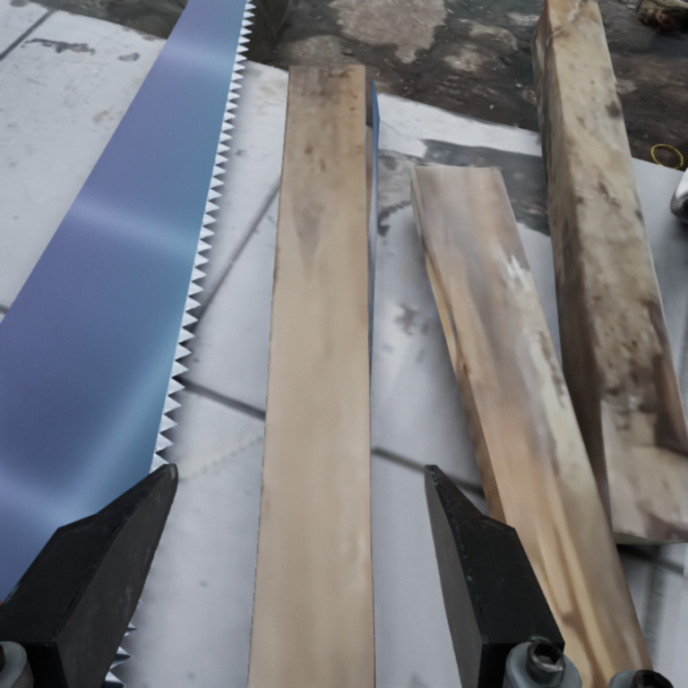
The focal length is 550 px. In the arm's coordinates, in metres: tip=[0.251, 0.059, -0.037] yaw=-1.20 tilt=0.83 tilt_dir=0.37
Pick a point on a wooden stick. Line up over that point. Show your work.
Wooden stick: pixel (318, 223)
Going straight down, the gripper lands at: (304, 477)
Error right in the image: about 0.002 m
Error up in the image: about 0.089 m
Image right, in the arm's axes = (cos(yaw), sin(yaw)) = (cos(-1.20), sin(-1.20)) = (0.362, -0.932)
Image up, in the arm's axes = (-sin(yaw), cos(yaw)) = (0.932, 0.362)
Move = error right * image right + error up * image up = 0.002 * (0.362, -0.932) + 0.089 * (0.932, 0.362) = (0.084, 0.030) m
New position = tip + move = (0.251, 0.059) + (0.084, 0.030) = (0.335, 0.089) m
Distance to move = sqrt(0.084^2 + 0.030^2) = 0.089 m
Lined up before moving (within 0.02 m)? 0.089 >= 0.02, so no
